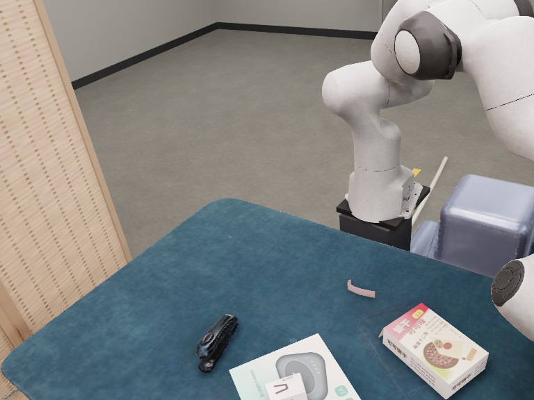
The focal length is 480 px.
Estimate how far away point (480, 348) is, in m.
0.825
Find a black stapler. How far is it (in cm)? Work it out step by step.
Pixel: (215, 341)
Edge pixels: (198, 367), (231, 315)
Span in pixels = √((231 - 198)² + (367 - 315)²) = 62 px
True span ≈ 11.5 cm
Depth = focal length · true span / span in pixels = 480 · 11.5 / 62 = 89.0 cm
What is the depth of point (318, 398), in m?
0.738
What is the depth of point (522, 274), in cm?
66.7
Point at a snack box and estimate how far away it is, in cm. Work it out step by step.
Pixel: (421, 346)
Edge pixels: (413, 370), (453, 327)
Span in pixels = √((453 - 413)² + (370 - 327)²) = 59 px
True span ≈ 10.7 cm
Depth = focal length · true span / span in pixels = 480 · 10.7 / 59 = 87.1 cm
